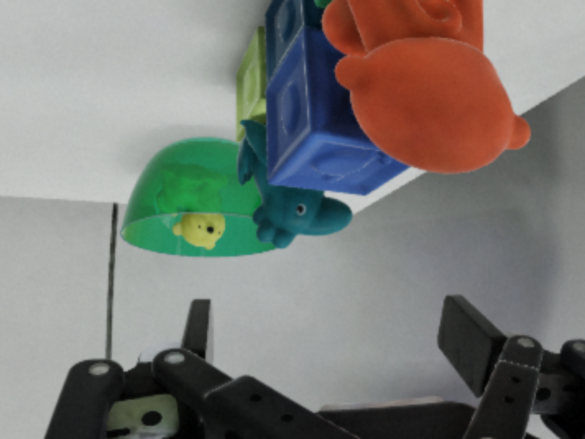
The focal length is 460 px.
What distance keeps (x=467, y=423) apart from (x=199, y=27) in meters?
0.247

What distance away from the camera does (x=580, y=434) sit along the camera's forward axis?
0.107 m

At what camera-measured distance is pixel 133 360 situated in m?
0.501

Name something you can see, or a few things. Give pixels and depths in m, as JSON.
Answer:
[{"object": "orange toy", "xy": [386, 43], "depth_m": 0.134}]

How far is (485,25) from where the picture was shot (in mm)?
253

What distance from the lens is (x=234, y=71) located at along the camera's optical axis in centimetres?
30.1

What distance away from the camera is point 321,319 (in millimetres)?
609

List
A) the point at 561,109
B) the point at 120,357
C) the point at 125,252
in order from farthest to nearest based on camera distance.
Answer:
the point at 561,109, the point at 125,252, the point at 120,357

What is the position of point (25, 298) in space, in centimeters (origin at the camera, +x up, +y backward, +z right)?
(-9.0, -47.0, -31.4)

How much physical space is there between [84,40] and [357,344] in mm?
517

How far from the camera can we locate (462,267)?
2.417ft

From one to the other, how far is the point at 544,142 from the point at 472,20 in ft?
3.193

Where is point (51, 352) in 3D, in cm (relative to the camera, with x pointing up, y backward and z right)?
(-15.3, -46.5, -27.9)

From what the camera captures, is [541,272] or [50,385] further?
[541,272]

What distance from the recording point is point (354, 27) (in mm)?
157

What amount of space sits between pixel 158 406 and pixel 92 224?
479 millimetres

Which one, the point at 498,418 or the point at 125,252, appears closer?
the point at 498,418

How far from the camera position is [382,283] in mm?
663
